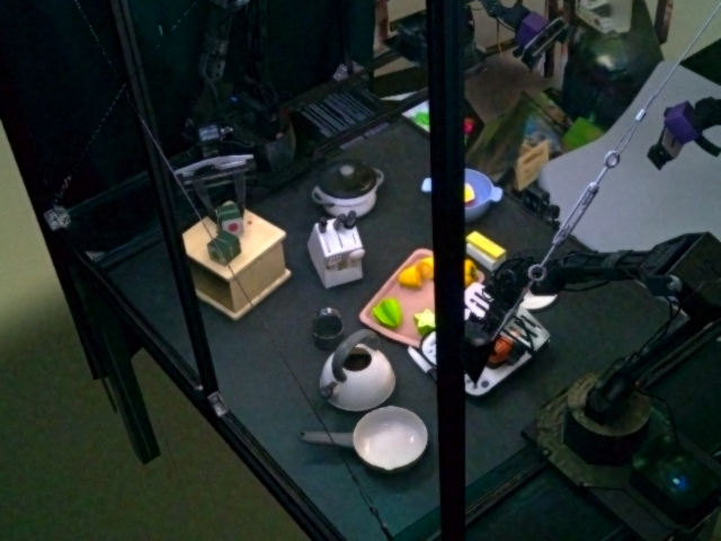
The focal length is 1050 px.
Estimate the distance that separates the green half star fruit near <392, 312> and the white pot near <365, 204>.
Around 0.30 m, point to point.

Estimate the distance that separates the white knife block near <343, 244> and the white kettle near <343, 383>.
Around 0.28 m, point to point.

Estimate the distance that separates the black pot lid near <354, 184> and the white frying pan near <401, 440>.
Around 0.56 m, point to point.

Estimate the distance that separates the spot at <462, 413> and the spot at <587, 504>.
Around 0.64 m, point to point.

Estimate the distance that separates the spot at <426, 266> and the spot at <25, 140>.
Around 0.78 m, point to point.

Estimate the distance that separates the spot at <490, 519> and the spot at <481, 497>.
Around 0.04 m, point to point.

